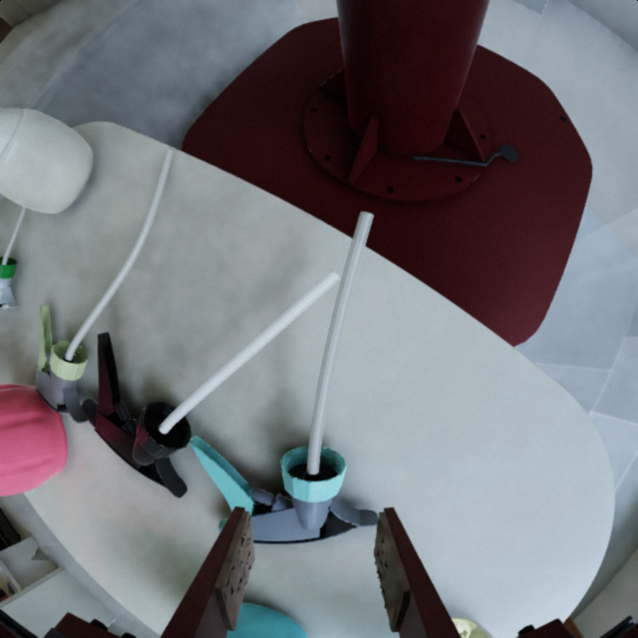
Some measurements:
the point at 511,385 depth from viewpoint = 14.8 centimeters.
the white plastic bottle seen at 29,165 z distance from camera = 13.7 centimeters.
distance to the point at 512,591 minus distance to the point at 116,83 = -20.8 centimeters.
